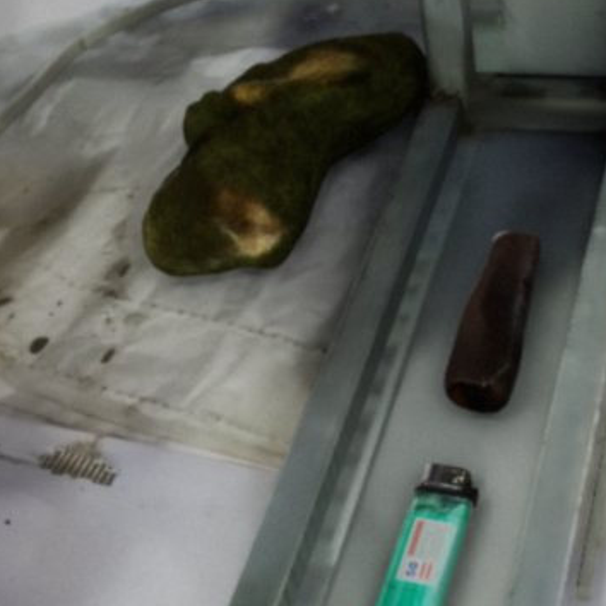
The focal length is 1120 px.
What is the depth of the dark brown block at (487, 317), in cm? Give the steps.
Actual size: about 3.0 cm
Edge pixels: (462, 310), (525, 328)
Size in pixels = sqrt((525 - 462)^2 + (328 - 310)^2) = 66 px
Distance = focal length * actual size / size in pixels = 1120 * 3.0 / 66 = 50.9 cm
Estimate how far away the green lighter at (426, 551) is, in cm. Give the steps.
Actual size: about 2.6 cm
Edge pixels: (397, 542), (456, 562)
Size in pixels = sqrt((456 - 397)^2 + (562 - 542)^2) = 62 px
Distance = focal length * actual size / size in pixels = 1120 * 2.6 / 62 = 47.0 cm
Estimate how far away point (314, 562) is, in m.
0.473
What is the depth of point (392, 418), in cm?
51.5
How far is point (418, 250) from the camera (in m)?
0.579
